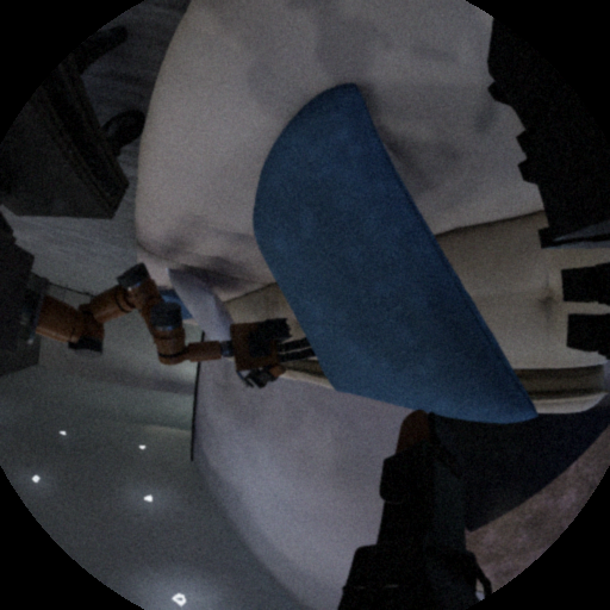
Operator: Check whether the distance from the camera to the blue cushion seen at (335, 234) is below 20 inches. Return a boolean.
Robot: true
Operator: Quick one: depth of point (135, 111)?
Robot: 17.9 inches
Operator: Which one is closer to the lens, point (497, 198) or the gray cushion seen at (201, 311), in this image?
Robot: point (497, 198)
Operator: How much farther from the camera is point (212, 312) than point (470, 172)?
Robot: 19.0 inches
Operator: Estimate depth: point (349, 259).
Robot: 7.3 inches
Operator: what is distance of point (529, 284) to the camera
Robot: 12.6 inches
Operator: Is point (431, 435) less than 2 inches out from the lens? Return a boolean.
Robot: false
